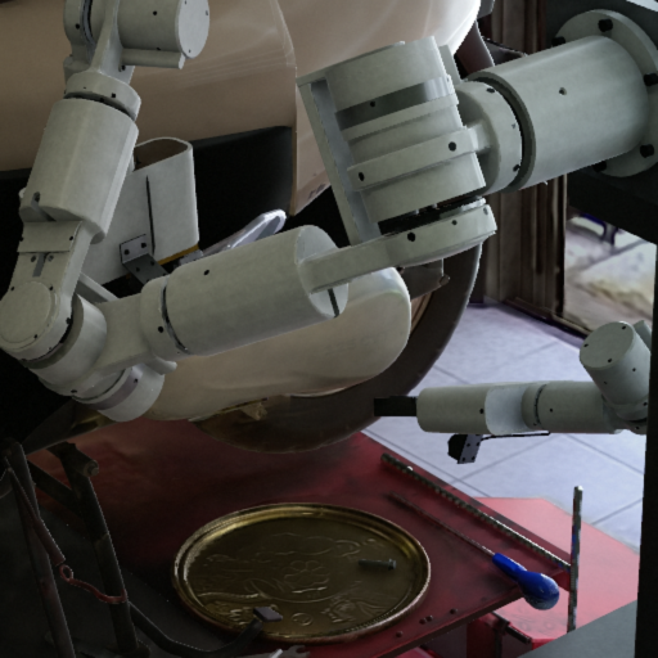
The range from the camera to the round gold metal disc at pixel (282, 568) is 274 centimeters.
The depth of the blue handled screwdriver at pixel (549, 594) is 267 centimeters.
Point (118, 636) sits 259 centimeters from the camera.
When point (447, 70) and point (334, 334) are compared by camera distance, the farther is point (334, 334).
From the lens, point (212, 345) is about 198 centimeters away.
